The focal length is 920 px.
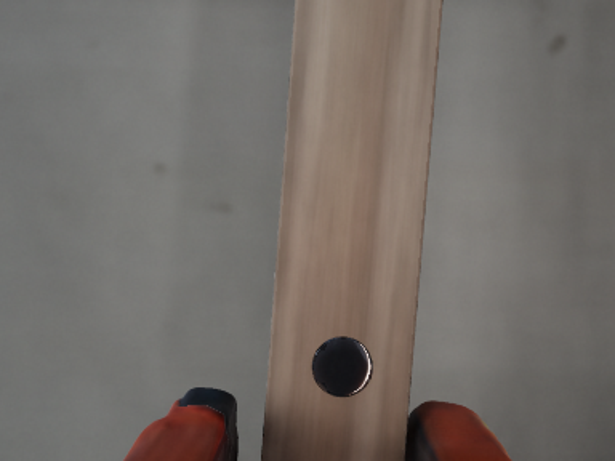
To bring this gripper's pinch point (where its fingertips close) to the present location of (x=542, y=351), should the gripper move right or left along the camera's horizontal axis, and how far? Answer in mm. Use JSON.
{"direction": "right", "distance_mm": 42}

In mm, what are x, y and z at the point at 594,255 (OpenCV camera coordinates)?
(55, 5, 175)

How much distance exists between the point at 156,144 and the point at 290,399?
0.07 meters

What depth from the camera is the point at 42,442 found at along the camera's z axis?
17.6 cm

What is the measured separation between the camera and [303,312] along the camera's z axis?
113 millimetres

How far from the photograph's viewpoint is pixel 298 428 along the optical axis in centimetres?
11.4

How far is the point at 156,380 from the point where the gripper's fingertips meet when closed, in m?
0.06

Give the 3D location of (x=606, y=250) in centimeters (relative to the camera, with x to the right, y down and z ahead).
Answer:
(5.7, 0.4, 17.5)

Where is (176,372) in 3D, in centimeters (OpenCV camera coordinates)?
(-2.5, 2.7, 17.5)

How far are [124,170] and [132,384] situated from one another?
41 mm

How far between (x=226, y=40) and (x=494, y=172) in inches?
2.18

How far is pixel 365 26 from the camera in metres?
0.11

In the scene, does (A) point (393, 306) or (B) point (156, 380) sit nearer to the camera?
(A) point (393, 306)

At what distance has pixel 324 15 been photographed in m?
0.11

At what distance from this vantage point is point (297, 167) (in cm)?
11.2

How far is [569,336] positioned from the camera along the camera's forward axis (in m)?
0.18

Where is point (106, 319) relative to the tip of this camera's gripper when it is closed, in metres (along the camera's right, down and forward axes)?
(-0.041, -0.012, 0.054)

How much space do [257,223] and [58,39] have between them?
0.162ft

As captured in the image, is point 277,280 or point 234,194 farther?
point 234,194

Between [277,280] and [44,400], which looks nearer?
[277,280]

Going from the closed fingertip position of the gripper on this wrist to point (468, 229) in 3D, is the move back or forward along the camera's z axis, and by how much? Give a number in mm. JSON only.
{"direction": "forward", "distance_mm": 54}

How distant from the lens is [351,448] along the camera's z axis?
114mm

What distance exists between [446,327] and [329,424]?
67 mm

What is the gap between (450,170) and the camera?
0.17 metres

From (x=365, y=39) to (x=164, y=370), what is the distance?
0.09m
